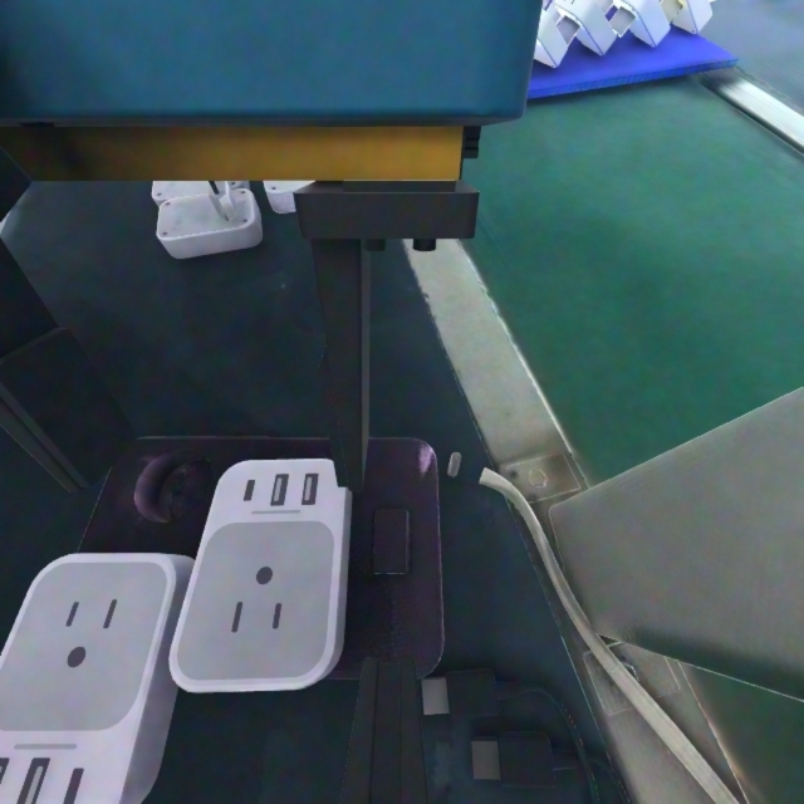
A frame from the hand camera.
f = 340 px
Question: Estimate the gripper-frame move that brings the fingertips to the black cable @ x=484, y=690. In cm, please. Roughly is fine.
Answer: 4 cm right, then 8 cm down, then 5 cm forward

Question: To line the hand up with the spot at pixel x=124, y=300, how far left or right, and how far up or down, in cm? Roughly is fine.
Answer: 23 cm left, then 10 cm up

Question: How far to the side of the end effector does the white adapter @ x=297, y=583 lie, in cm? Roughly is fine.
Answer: 4 cm left

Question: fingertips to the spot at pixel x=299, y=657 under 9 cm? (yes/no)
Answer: yes

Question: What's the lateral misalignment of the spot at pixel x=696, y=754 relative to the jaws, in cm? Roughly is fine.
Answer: 13 cm right

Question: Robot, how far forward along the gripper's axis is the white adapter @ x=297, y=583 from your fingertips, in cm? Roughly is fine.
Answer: 4 cm

